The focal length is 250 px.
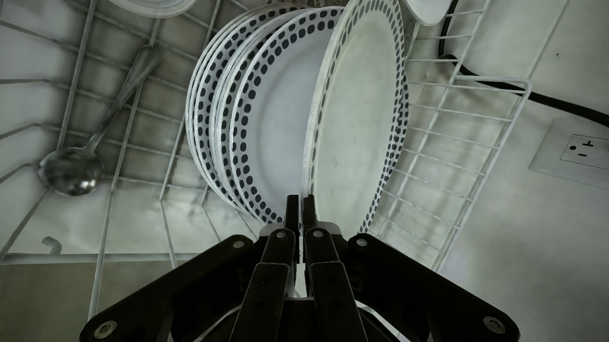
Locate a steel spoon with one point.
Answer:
(72,165)

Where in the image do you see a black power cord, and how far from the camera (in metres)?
(575, 109), 0.258 metres

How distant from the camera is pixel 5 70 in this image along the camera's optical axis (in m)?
0.20

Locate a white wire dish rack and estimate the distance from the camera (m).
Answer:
[54, 245], 0.184 m

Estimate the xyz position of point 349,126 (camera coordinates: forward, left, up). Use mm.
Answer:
(238, -42, 42)

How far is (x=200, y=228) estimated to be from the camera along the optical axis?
1.087ft

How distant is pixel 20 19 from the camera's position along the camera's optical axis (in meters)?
0.20

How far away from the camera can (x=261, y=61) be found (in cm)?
21.9

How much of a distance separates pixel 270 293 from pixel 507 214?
0.39 m

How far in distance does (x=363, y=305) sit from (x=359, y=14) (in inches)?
18.14

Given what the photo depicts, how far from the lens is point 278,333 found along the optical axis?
71mm

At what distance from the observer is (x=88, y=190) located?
241 millimetres

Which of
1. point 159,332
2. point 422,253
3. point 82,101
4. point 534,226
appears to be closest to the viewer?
point 159,332

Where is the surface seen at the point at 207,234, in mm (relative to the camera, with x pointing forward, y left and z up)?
(340, 129, -85)

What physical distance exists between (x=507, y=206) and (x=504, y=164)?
6.1cm

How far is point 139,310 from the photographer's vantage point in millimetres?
78

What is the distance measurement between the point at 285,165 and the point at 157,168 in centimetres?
14.1

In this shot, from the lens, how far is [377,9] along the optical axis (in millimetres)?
203

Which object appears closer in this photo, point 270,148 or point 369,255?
point 369,255

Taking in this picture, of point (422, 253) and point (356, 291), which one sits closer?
point (356, 291)
